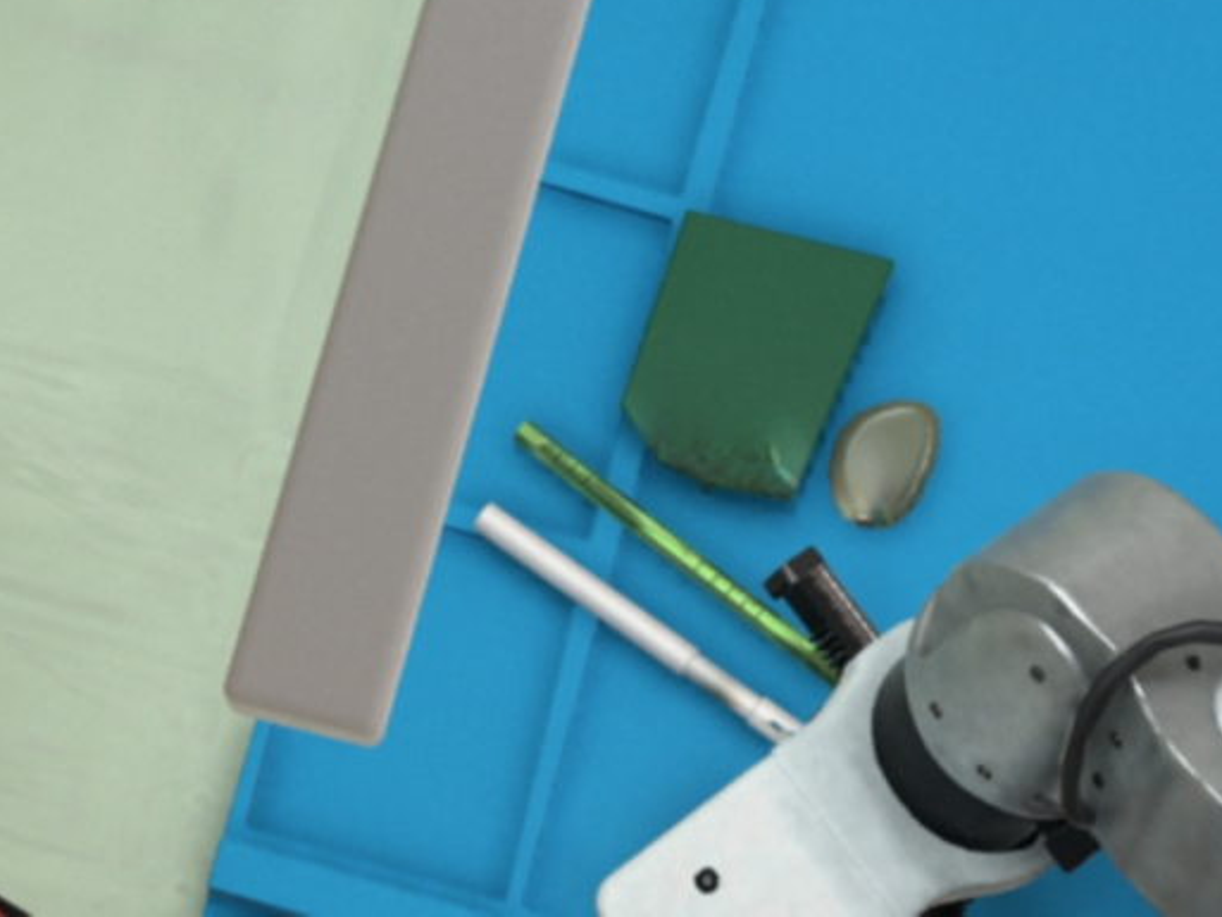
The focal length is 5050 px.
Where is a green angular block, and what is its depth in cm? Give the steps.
Position in the image: (730, 289)
Edges: (701, 492), (790, 235)
Span in pixels = √((790 - 701)² + (492 - 235)²) = 272 px
Physical span ≈ 7.5 cm
Distance = focal length · physical span / span in pixels = 5050 · 7.5 / 272 = 139.2 cm
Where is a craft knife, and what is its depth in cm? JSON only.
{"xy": [575, 575], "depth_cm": 132.0}
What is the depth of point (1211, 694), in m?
1.053
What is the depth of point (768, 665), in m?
1.323
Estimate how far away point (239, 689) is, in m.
0.646
